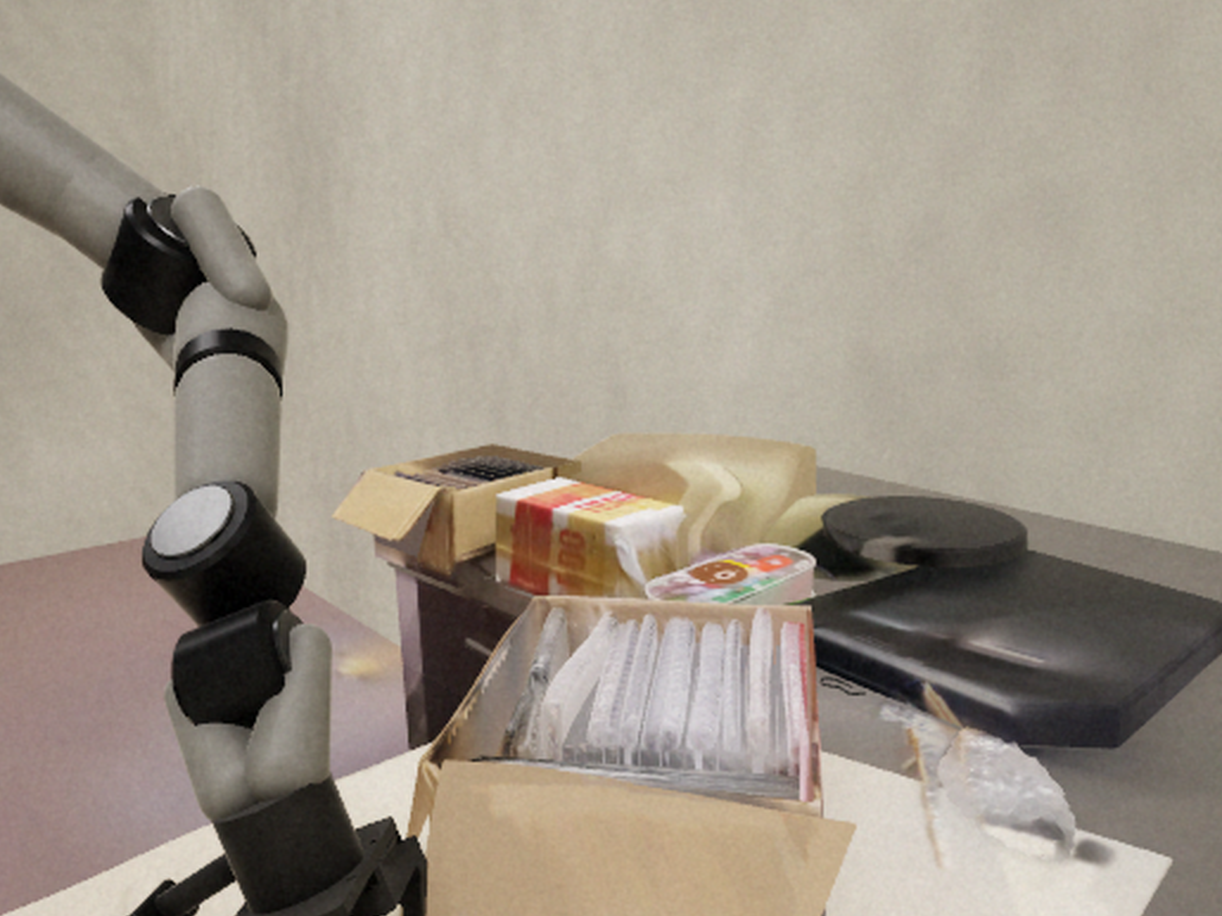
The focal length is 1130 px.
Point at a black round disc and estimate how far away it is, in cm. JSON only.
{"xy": [881, 542], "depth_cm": 113.8}
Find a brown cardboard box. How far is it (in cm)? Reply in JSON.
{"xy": [404, 509], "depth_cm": 125.3}
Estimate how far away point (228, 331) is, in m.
0.680
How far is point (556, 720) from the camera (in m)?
0.690
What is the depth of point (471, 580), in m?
1.270
